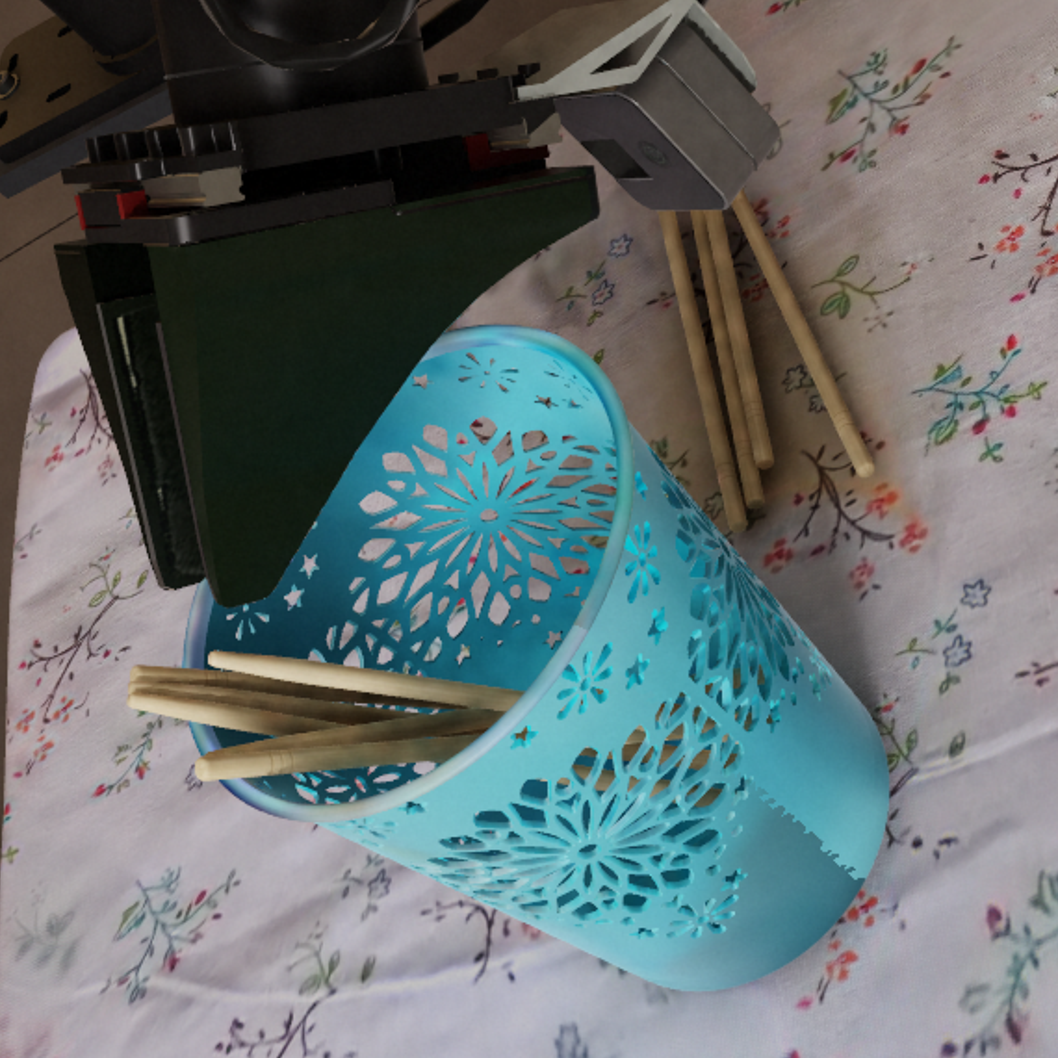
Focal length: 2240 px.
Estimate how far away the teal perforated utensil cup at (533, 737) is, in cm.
53.1
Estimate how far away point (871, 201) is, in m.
0.709
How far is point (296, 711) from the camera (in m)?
0.543
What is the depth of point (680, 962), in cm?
58.6
